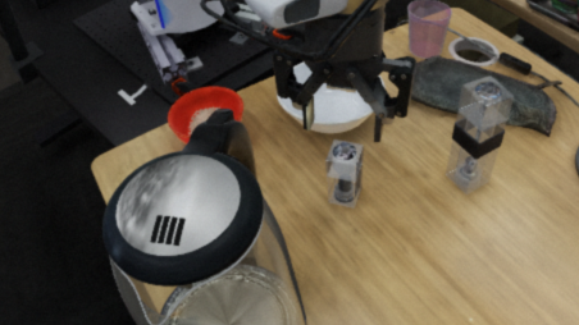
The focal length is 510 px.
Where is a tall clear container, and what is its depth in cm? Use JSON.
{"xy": [474, 158], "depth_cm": 61.5}
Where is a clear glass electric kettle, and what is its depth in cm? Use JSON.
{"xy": [195, 209], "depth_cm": 33.3}
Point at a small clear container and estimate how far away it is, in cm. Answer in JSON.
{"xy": [340, 192], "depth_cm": 63.3}
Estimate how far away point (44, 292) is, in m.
1.387
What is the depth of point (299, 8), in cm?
39.0
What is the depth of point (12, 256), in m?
1.466
